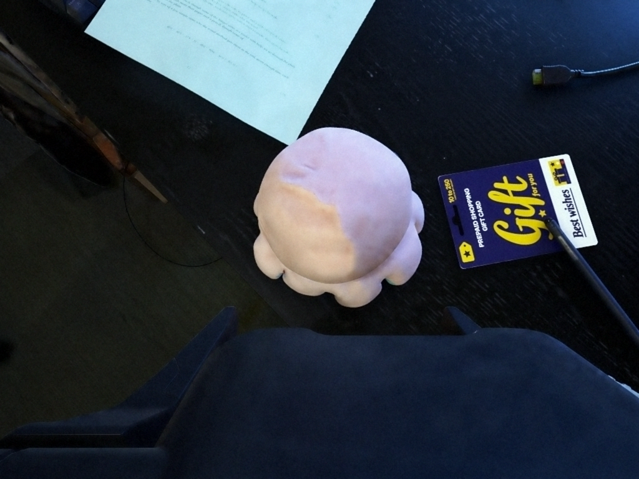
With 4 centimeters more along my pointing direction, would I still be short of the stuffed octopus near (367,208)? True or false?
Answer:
true
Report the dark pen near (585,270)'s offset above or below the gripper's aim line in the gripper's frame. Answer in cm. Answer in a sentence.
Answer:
The gripper's vertical error to the dark pen near (585,270), expressed in its own frame, is 8.5 centimeters down.
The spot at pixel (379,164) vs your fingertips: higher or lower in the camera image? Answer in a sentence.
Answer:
The spot at pixel (379,164) is higher in the camera image.
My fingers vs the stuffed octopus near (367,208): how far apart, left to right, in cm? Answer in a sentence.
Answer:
I need to move sideways to line up with the stuffed octopus near (367,208), and the move is 2.0 centimeters right.
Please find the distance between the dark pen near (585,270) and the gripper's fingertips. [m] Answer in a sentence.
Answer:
Measured at the fingertips, my distance to the dark pen near (585,270) is 0.289 meters.
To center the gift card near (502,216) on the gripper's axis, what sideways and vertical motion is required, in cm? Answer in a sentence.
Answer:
In the end effector's frame, pointing the fingers straight at the gift card near (502,216) calls for a shift of 16.5 centimeters right and 5.1 centimeters down.
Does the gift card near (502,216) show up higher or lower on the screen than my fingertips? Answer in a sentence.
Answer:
The gift card near (502,216) is higher in the picture.
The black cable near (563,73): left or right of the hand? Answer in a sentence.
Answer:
The side of the gripper that the black cable near (563,73) is on is the right.
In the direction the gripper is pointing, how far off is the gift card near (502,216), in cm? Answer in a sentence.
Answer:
In the pointing direction, the distance still to close between the jaws and the gift card near (502,216) is 19.0 centimeters.
